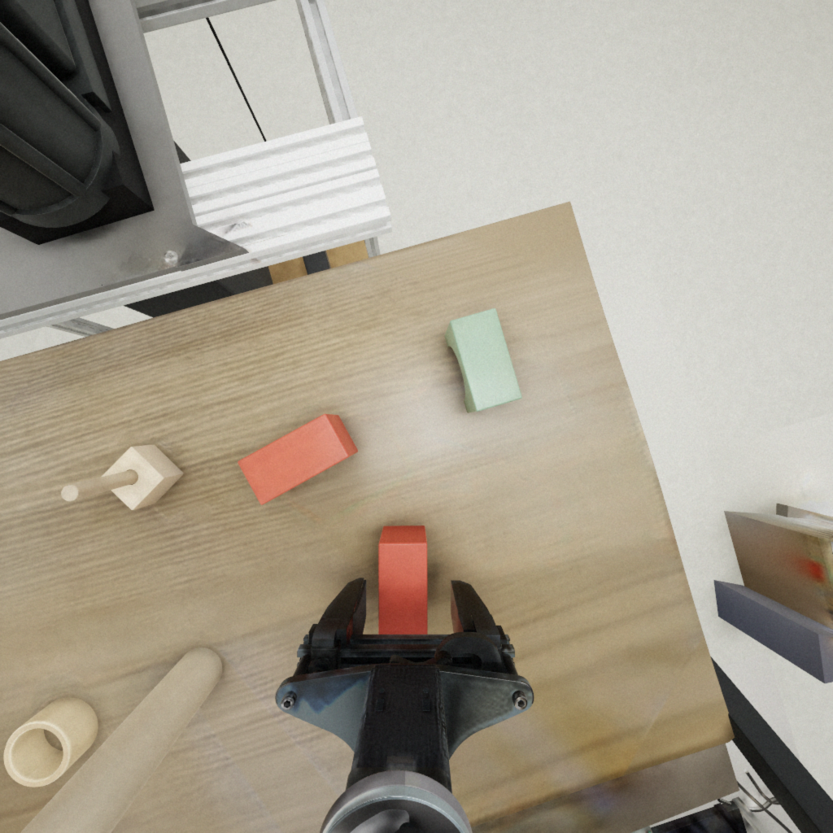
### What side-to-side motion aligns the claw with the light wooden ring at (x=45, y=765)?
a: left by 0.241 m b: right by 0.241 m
a: left by 0.241 m

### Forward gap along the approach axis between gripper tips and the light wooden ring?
0.016 m

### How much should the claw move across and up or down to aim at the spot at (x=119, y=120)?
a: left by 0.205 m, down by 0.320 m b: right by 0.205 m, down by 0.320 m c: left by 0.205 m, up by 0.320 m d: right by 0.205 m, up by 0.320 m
c: left by 0.205 m, up by 0.320 m

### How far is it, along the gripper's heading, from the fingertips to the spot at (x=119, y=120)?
0.012 m

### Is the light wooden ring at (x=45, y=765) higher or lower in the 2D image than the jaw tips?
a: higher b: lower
b: lower

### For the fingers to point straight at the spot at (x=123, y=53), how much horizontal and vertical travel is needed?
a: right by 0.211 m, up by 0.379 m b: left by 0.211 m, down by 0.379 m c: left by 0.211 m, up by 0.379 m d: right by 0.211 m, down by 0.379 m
c: left by 0.211 m, up by 0.379 m

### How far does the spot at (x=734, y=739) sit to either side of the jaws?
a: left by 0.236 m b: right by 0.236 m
b: right by 0.236 m

